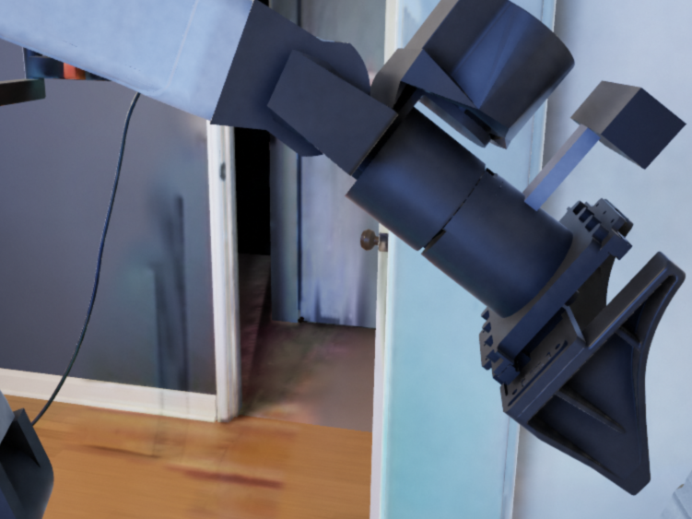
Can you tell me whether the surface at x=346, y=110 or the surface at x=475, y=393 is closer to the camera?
surface at x=346, y=110
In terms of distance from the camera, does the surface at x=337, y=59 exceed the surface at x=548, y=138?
no
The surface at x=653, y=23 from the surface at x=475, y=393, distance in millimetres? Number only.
357
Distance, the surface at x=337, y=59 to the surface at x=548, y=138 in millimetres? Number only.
388
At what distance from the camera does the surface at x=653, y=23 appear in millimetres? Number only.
635
